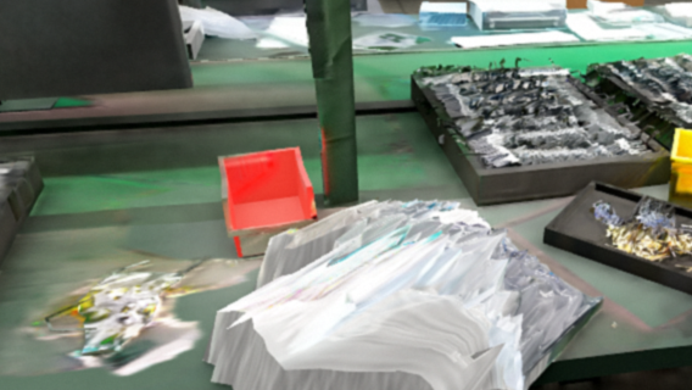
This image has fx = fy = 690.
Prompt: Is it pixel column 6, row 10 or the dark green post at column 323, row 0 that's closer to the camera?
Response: dark green post at column 323, row 0

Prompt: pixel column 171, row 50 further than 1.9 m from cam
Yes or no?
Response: No.

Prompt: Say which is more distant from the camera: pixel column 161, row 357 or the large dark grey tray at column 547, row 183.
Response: large dark grey tray at column 547, row 183

